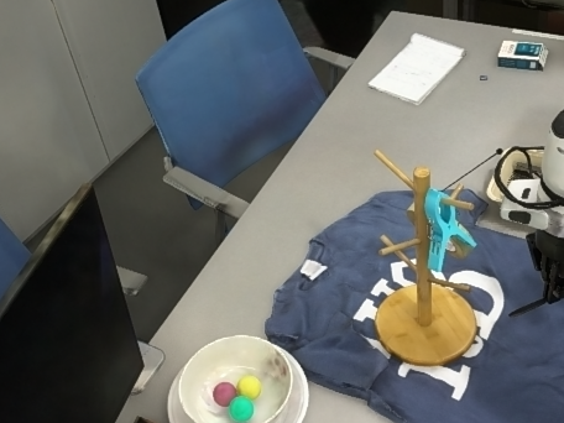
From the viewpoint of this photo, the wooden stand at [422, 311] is 4.6 feet away.
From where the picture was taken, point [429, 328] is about 4.7 feet away.
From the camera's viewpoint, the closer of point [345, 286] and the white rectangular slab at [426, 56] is point [345, 286].
